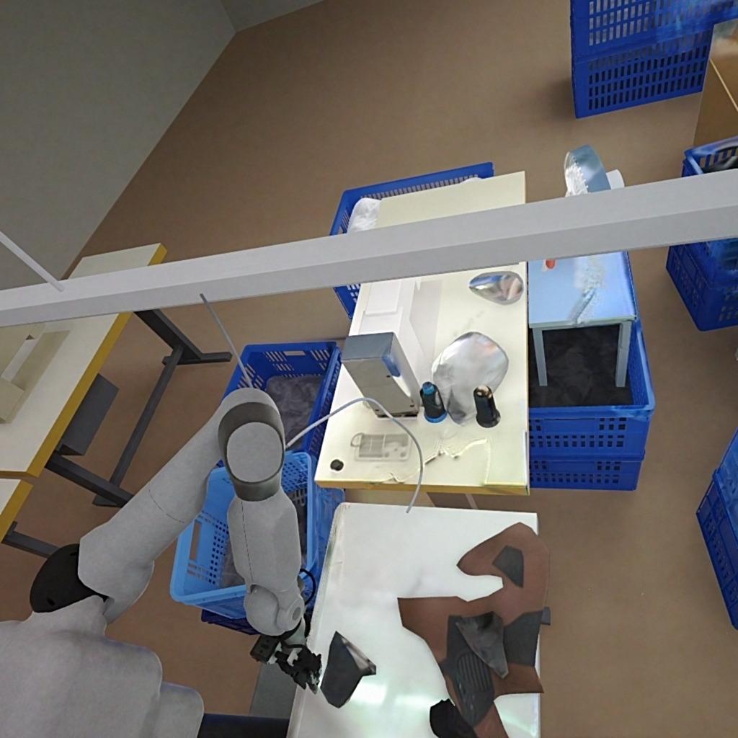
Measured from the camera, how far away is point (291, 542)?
0.793 metres

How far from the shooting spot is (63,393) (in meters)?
1.975

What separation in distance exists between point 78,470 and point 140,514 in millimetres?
1805

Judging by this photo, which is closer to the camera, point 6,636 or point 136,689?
point 6,636

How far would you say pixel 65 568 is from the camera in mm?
690

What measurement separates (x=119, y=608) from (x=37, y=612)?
0.103 meters

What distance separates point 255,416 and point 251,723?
31.87 inches

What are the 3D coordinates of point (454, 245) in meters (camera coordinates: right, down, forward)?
(0.109, -0.158, 0.628)

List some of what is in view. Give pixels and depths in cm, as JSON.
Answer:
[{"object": "blue based thread cone", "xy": [434, 399], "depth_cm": 124.1}, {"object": "black thread cone", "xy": [489, 413], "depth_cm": 120.5}]

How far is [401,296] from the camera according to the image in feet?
4.334

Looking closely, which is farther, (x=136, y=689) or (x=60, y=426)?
(x=60, y=426)

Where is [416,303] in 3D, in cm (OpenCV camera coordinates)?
(15.4, -20.9, 157.6)

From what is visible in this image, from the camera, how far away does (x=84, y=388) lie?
2.010 metres

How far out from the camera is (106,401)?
87.26 inches

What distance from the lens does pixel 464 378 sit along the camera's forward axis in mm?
1254

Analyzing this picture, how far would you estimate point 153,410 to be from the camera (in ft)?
8.730

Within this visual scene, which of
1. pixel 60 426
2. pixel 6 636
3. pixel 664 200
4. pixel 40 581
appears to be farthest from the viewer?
pixel 60 426

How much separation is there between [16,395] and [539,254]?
2.206 meters
